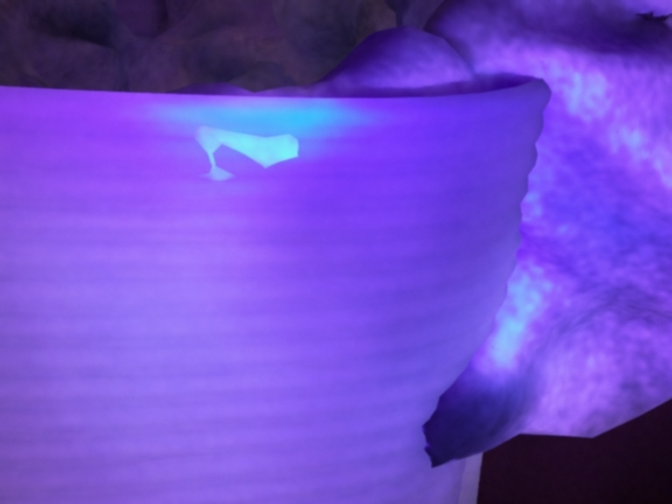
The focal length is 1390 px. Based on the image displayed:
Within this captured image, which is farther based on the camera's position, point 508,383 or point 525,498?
point 525,498

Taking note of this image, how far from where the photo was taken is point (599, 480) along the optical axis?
0.661 metres

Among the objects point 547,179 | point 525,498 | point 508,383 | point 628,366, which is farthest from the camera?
point 525,498

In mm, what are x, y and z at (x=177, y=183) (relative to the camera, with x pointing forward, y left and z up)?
(300, 34, 15)

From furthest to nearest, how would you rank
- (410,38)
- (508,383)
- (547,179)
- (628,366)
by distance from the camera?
(628,366) > (508,383) > (547,179) > (410,38)

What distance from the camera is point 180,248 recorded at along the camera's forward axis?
31.0 cm

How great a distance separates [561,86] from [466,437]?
9.9 cm

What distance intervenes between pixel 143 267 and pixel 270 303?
3.2 centimetres

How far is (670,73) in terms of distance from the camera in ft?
1.159

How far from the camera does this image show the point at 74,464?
0.343 meters

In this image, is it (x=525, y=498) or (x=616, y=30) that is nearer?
(x=616, y=30)

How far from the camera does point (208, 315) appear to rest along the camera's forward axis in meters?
0.323

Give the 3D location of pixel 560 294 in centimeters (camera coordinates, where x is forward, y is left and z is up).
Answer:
(38.2, -6.2, -1.2)

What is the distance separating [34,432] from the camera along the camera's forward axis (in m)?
0.336

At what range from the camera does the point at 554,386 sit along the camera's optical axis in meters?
0.397

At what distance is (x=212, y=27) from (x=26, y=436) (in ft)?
1.017

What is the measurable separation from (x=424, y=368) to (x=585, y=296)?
0.056 m

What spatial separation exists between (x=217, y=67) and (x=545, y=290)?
26.3 cm

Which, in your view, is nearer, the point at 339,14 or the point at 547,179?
the point at 547,179

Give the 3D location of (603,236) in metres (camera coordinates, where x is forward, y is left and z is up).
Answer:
(0.367, -0.071, 0.004)

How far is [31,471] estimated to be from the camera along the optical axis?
0.344 meters

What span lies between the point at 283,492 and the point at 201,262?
8.0cm

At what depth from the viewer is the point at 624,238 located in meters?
0.366
